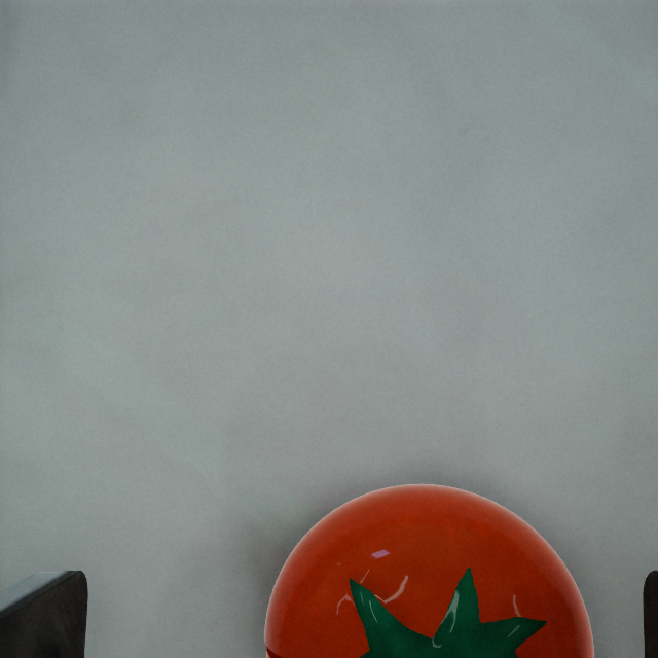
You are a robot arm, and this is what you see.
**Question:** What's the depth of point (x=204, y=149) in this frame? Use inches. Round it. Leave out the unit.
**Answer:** 7

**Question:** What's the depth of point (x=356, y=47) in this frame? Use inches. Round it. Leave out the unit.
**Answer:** 7

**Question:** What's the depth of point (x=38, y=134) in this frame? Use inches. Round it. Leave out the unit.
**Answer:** 7

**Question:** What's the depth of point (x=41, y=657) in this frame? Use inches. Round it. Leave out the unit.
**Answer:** 4

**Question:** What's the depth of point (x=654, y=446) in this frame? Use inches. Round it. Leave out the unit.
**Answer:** 6

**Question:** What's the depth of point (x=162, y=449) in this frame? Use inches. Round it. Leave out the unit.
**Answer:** 7

